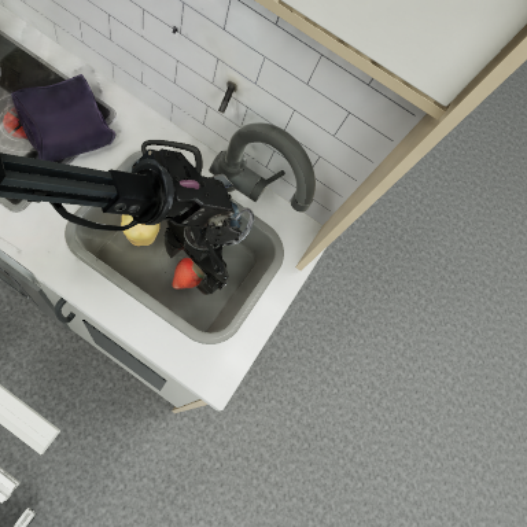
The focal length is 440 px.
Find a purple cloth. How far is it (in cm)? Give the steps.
Location: (70, 115)
Endpoints: (24, 130), (97, 106)
Size in the image = sqrt((97 - 24)**2 + (130 - 106)**2) = 77 px
Real size ~ 9.5 cm
Depth = focal length * real size / size in the image = 440 * 9.5 / 77 = 54.3 cm
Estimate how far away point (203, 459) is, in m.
1.044
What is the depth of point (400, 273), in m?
1.302
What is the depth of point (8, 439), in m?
0.992
